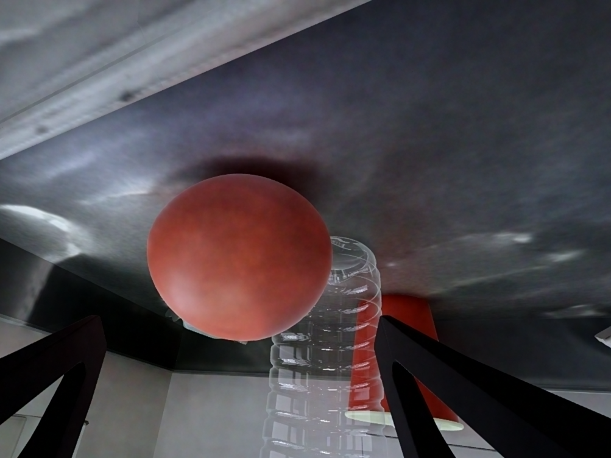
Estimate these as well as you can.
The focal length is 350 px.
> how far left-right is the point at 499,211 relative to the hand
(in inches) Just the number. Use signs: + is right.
4.7
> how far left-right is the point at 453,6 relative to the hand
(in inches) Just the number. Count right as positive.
2.3
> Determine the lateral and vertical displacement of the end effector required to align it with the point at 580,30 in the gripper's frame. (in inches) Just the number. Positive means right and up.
[3.6, 3.4]
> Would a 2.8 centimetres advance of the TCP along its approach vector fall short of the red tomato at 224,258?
no
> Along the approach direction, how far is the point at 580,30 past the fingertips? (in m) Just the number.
0.017
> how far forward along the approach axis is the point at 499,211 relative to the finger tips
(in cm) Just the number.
6.0
